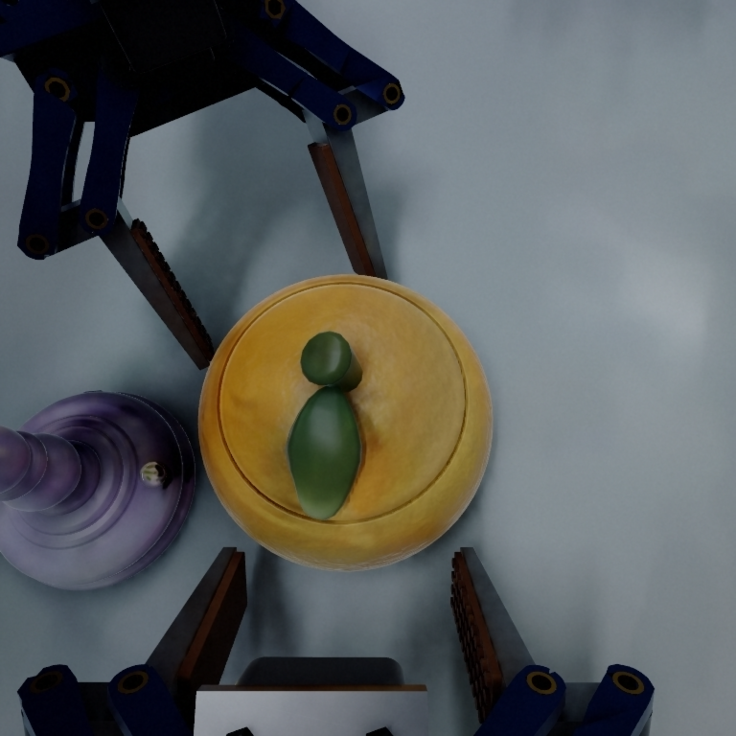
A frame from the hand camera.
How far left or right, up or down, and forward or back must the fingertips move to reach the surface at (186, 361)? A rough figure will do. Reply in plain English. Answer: Relative to the gripper's fingertips, the surface at (186, 361) is positioned 7 cm left, 6 cm up and 5 cm forward.
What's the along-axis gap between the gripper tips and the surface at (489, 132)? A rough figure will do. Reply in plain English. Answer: The approach depth from the fingertips to the surface at (489, 132) is about 11 cm.
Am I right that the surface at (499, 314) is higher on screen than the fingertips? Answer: Yes.
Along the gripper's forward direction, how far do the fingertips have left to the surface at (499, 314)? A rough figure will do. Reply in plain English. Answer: Moving straight along its axis, the tool tip reaches the level of the surface at (499, 314) after 6 cm.
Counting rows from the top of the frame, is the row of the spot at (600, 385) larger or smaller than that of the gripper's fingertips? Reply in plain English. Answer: The row number is smaller for the spot at (600, 385).
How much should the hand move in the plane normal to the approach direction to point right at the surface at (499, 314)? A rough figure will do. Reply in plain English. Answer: The alignment correction needed for the surface at (499, 314) in the gripper's own frame is 6 cm right and 8 cm up.
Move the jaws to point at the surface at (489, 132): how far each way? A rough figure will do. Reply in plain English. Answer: The planar move that aligns the end effector with the surface at (489, 132) is 7 cm right and 17 cm up.
